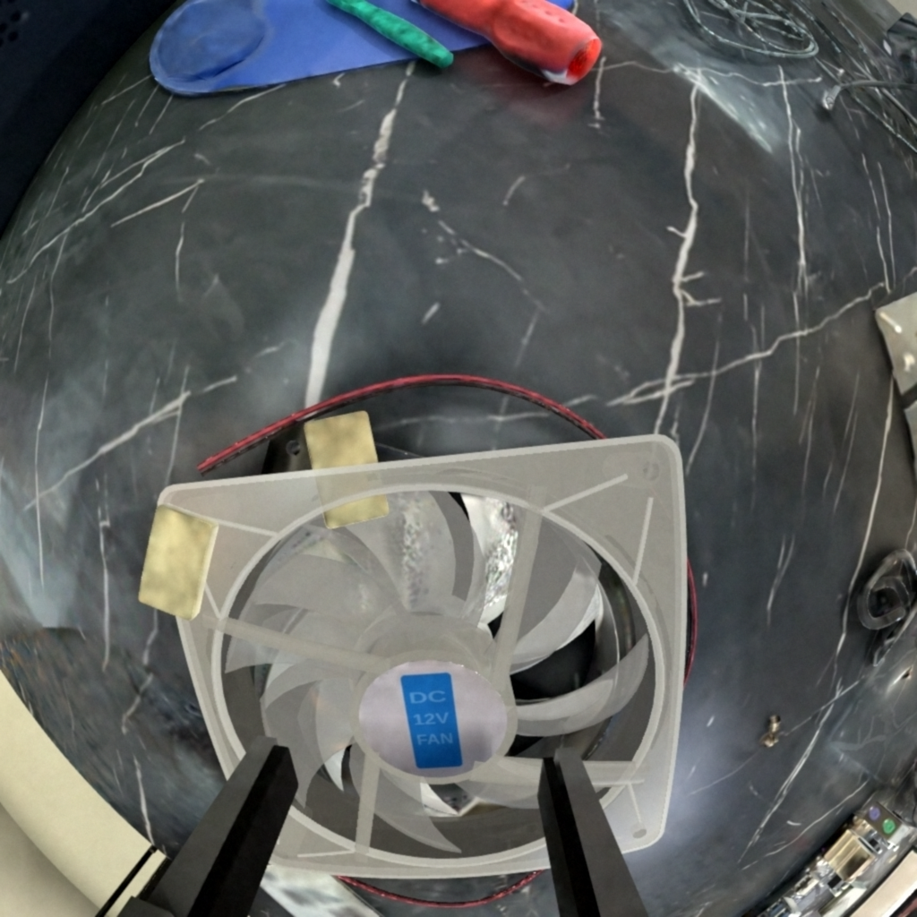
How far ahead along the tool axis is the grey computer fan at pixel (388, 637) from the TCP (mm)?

Still 34mm.

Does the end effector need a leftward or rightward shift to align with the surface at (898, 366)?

Should be right.

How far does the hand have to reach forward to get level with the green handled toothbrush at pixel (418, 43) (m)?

0.083m in the pointing direction.

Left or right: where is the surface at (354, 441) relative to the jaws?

Pretty sure it's left.

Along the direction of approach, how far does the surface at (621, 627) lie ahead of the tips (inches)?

About 1.8in, forward only.

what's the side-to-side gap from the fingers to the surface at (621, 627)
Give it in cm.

From here, 5.5cm right.

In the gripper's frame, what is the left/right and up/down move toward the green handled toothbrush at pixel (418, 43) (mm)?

Go 7mm left and 222mm up.

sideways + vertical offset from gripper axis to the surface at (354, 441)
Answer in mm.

The gripper should go 13mm left and 63mm up.

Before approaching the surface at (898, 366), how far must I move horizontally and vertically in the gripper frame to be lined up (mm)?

Move the gripper 208mm right and 96mm up.

